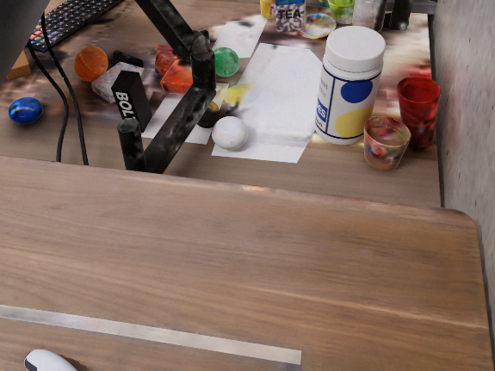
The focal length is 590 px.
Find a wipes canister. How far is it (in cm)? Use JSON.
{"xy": [361, 65], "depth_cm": 101.5}
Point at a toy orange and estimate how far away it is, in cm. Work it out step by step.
Location: (89, 62)
Endpoints: (74, 64), (107, 64)
Apparent size = 107 - 74 = 33 px
True size ≈ 7.2 cm
Depth = focal length * true size / apparent size = 590 * 7.2 / 33 = 128.7 cm
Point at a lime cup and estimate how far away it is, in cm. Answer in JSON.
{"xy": [337, 0], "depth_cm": 143.8}
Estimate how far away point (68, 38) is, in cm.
145.7
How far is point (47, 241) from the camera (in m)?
0.83
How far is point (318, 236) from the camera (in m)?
0.81
